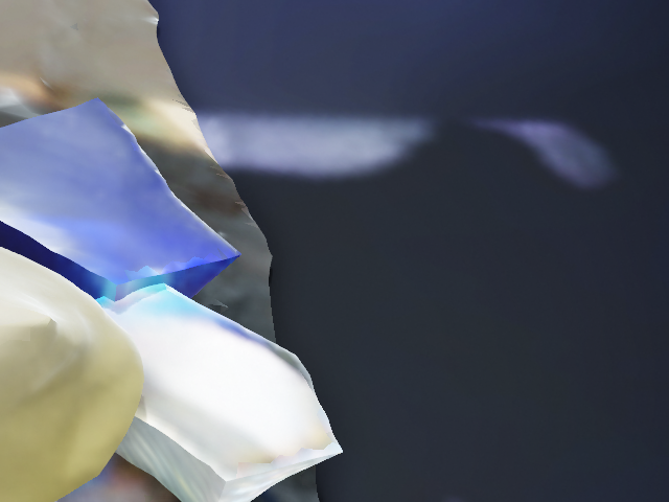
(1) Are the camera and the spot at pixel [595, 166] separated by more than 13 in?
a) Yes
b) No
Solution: a)
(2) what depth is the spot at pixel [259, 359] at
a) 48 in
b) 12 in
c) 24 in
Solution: c)
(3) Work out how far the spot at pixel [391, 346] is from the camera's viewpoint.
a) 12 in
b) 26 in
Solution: b)
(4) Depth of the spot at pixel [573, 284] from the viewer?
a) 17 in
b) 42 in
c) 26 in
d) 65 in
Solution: c)
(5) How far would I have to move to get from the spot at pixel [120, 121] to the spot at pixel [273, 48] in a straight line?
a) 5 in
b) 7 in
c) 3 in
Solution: c)
